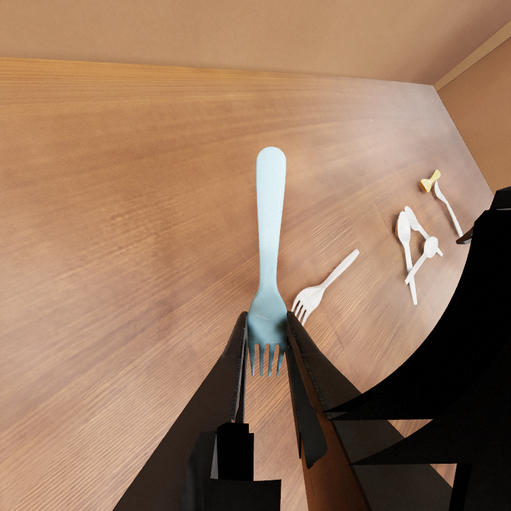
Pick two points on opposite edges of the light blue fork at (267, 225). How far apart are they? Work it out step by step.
Real size: about 13.1 cm
Edges: (267, 147), (267, 343)
Apparent size = 343 - 147 = 196 px
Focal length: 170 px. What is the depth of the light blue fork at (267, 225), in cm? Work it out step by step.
Distance = focal length * real size / apparent size = 170 * 13.1 / 196 = 11.4 cm
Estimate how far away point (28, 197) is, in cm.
12.4
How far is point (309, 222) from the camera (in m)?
0.231
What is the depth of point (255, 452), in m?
0.147
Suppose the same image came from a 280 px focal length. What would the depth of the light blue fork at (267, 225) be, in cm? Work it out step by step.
Distance = focal length * real size / apparent size = 280 * 13.1 / 196 = 18.7 cm
